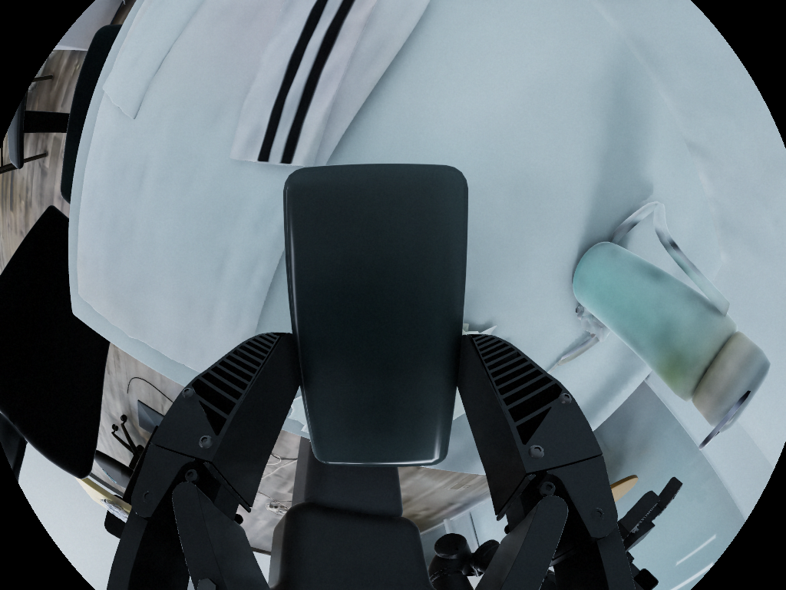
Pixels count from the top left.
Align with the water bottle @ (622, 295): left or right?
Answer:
Right
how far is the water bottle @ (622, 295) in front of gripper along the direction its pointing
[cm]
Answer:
7.7 cm
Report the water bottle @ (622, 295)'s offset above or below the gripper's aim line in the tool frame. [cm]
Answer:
Down by 1.8 cm
